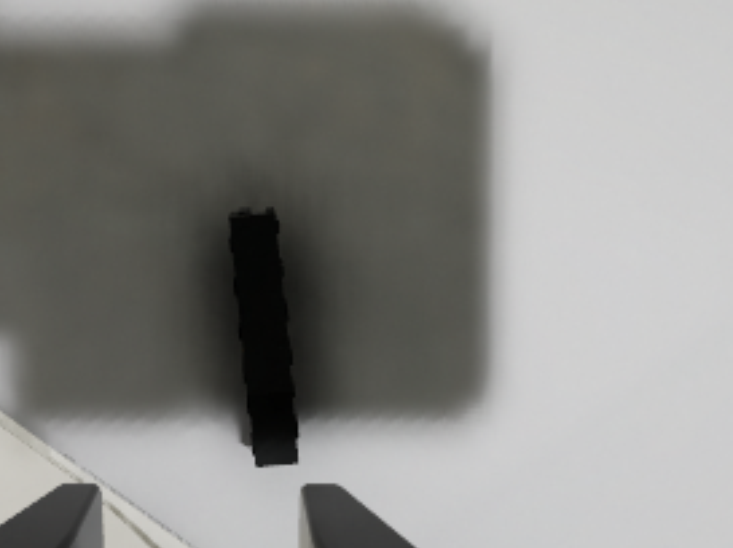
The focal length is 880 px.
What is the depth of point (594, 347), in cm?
14.7
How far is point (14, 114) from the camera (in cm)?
14.2
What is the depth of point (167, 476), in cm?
14.9
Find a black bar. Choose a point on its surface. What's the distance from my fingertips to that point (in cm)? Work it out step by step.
Where the fingertips would meet: at (201, 533), depth ≈ 9.3 cm
Black bar: at (264, 302), depth ≈ 13.3 cm
Forward = object depth − fingertip depth = 13.3 − 9.3 = 4.0 cm
Right of the fingertips ≈ 0.8 cm
Down from the fingertips ≈ -2.0 cm
Total distance = √(forward² + right² + down²) = √(4.0² + 0.8² + (-2.0)²) = 4.5 cm
